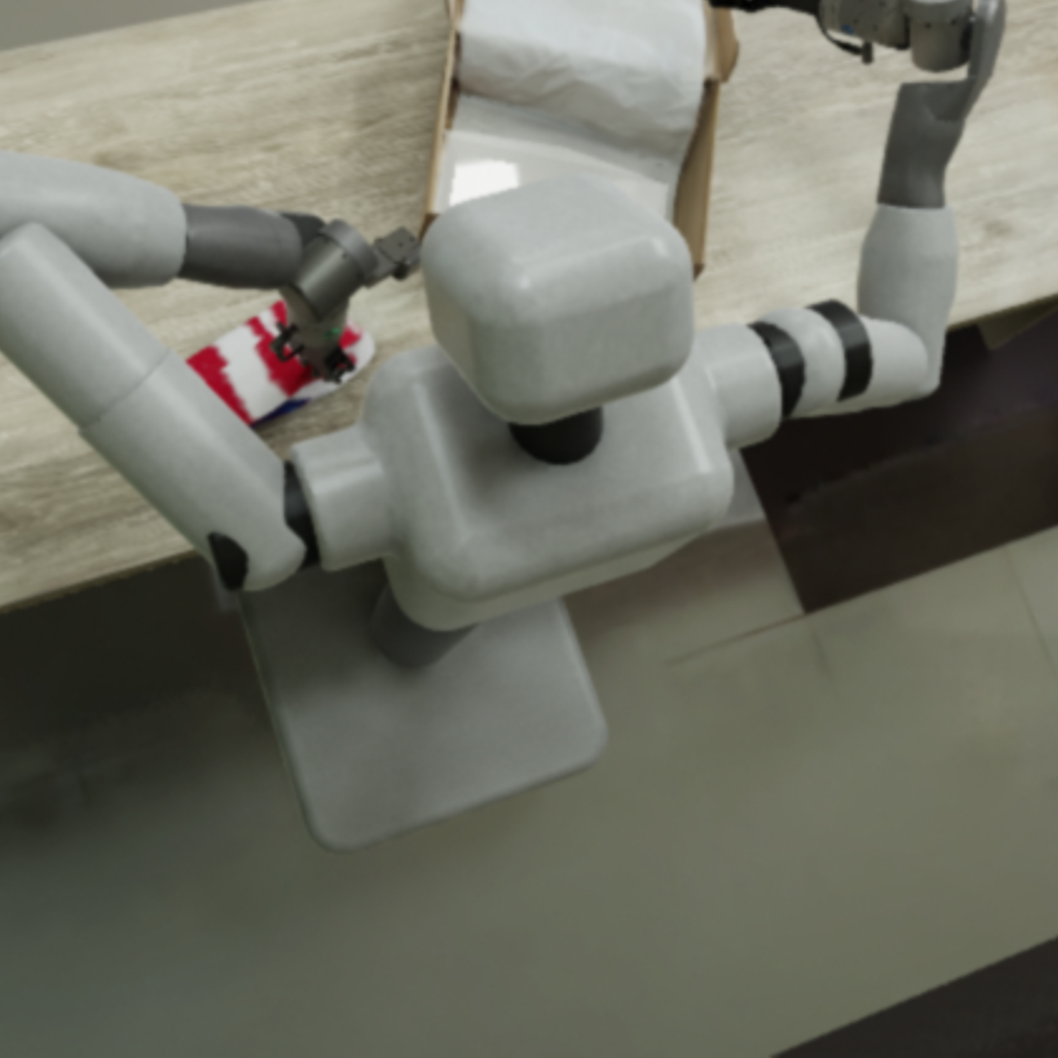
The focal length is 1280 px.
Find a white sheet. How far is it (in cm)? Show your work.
Location: (627, 74)
Edge pixels: (460, 58), (698, 107)
Span in pixels = √((698 - 460)² + (107 - 58)²) = 243 px
Physical span ≈ 27.5 cm
Distance from the camera = focal length · physical span / span in pixels = 1280 · 27.5 / 243 = 144.9 cm
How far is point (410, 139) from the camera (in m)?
1.501
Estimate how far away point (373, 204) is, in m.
1.472
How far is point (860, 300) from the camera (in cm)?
128.2
